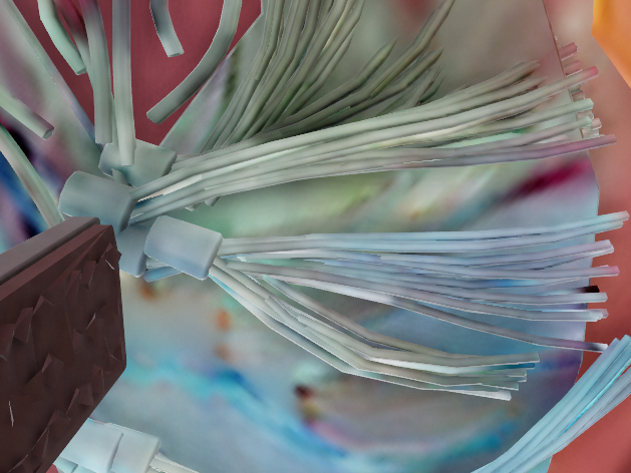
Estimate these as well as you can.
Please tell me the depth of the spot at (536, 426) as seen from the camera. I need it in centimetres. Around 12.8cm
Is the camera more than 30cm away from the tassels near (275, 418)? No
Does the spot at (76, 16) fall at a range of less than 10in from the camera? Yes
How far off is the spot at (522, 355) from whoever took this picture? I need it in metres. Around 0.123m
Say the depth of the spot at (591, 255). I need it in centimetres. Around 12.6cm
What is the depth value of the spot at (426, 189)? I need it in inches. Around 5.0in
